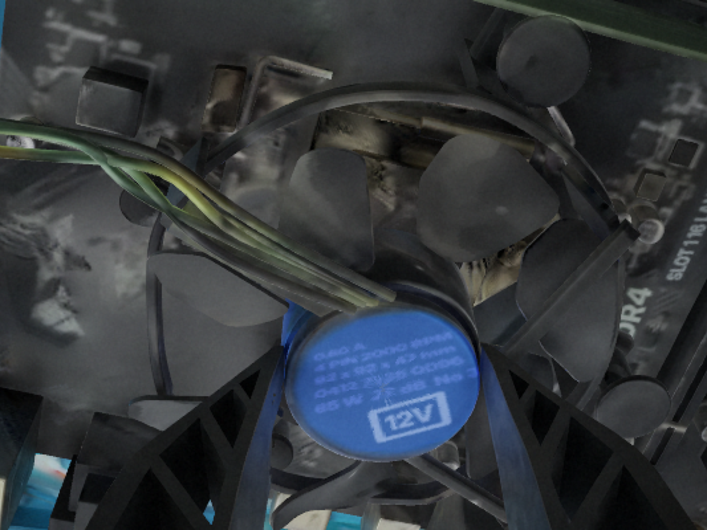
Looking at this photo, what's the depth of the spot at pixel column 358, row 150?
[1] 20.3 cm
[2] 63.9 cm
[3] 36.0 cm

1

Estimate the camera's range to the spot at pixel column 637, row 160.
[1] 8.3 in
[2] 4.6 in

1

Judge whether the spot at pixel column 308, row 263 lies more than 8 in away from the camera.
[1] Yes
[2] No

2

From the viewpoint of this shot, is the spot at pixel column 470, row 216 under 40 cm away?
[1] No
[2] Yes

2

